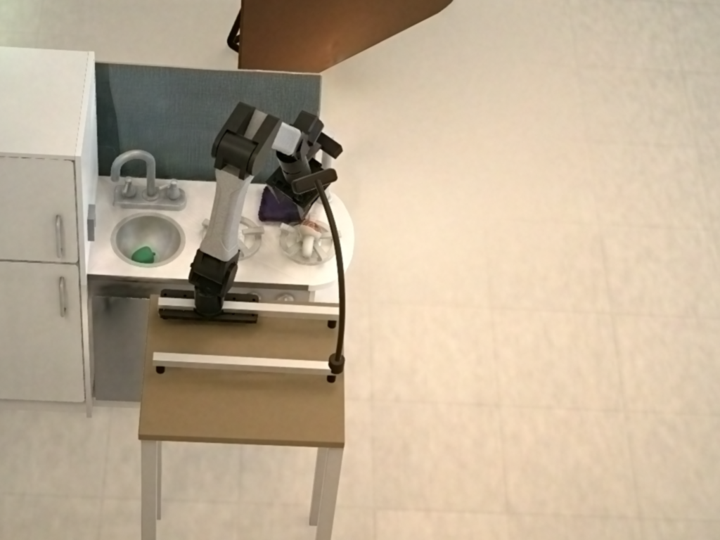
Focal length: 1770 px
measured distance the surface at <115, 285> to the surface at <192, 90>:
0.5 m
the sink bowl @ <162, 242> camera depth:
3.9 m
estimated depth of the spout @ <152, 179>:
3.9 m
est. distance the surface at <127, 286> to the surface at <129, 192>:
0.2 m
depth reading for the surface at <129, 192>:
3.9 m
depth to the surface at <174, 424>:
3.4 m
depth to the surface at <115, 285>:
3.8 m
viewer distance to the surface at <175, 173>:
4.1 m
